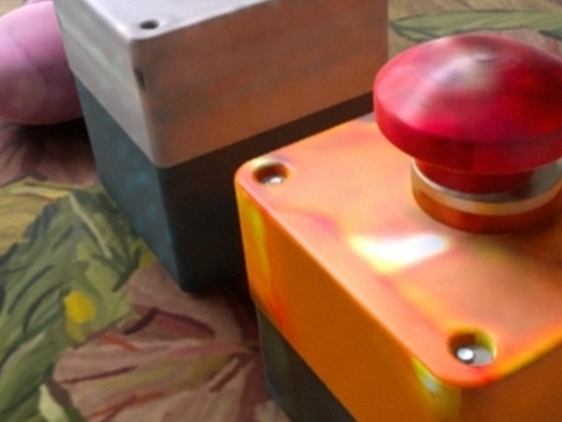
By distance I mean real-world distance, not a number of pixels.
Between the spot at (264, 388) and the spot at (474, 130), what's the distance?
Roughly 10.2 cm in a straight line.
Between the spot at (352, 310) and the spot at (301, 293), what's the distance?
Roughly 2.0 cm in a straight line.
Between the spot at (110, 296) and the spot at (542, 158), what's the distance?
Roughly 14.5 cm in a straight line.
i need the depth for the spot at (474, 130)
About 13.8 cm from the camera.
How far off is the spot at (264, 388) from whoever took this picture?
The depth is 21.4 cm.
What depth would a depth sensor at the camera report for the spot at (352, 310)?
Estimated at 14.6 cm.
